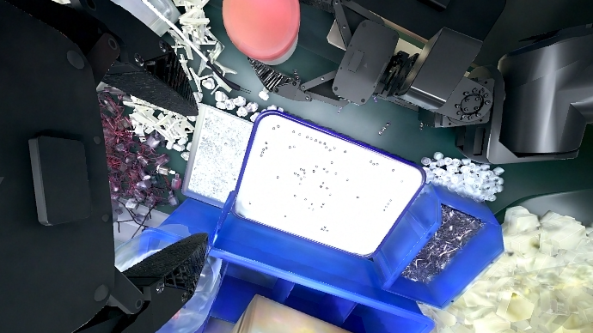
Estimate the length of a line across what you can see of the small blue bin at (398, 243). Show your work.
Real size ≈ 20.6 cm
Opposite edges: (408, 298), (476, 202)
Size in pixels = √((476 - 408)² + (298 - 202)²) = 118 px
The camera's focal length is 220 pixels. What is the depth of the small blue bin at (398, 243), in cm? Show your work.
Depth = focal length · real size / size in pixels = 220 · 20.6 / 118 = 38.4 cm
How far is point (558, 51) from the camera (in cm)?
20.8
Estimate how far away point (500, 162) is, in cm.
24.6
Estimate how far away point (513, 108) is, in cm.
24.2
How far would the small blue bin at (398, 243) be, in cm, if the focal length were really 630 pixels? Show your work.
Depth = focal length · real size / size in pixels = 630 · 20.6 / 118 = 110.0 cm
